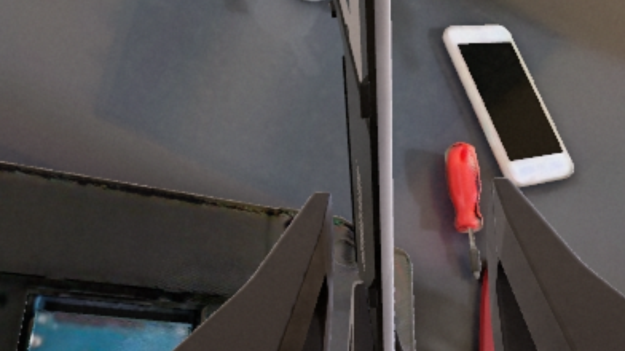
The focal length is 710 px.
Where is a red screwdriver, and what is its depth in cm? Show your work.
Pixel: (463, 182)
Edge pixels: (459, 142), (472, 272)
Apparent size = √((472 - 459)² + (272 - 142)²) = 131 px
Actual size ≈ 9.4 cm
Distance from the camera = focal length · actual size / apparent size = 710 · 9.4 / 131 = 50.9 cm
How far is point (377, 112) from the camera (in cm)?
11.5
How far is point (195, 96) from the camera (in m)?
0.453
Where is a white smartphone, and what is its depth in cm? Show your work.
Pixel: (498, 82)
Edge pixels: (471, 25), (543, 181)
Apparent size = √((543 - 471)² + (181 - 25)²) = 172 px
Actual size ≈ 14.5 cm
Distance from the camera = focal length · actual size / apparent size = 710 · 14.5 / 172 = 59.9 cm
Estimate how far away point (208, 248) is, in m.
0.366
